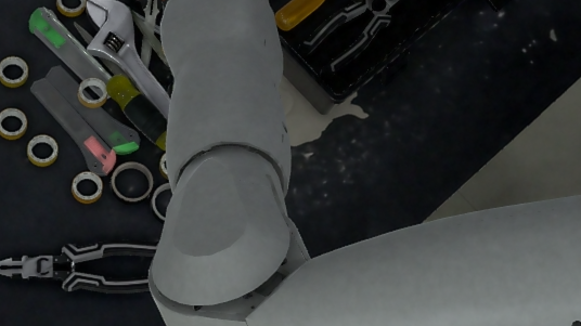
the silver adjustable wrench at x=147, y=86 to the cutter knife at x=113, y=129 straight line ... 7 cm
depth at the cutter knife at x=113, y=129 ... 162 cm
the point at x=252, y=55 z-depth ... 121 cm
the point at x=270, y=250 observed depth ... 99 cm
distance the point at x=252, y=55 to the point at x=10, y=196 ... 49 cm
